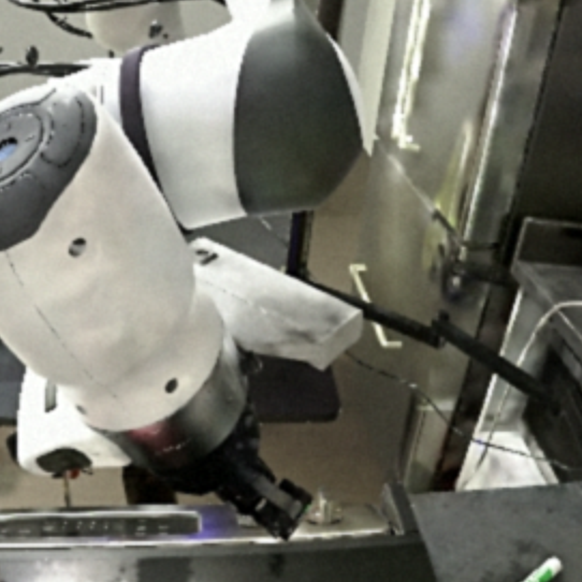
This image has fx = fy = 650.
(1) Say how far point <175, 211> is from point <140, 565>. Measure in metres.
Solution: 0.473 m
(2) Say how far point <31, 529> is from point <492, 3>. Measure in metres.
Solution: 1.288 m
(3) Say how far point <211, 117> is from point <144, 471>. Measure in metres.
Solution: 0.834 m
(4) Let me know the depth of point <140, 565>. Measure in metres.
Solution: 0.631 m
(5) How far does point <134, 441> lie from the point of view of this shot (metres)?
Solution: 0.293 m
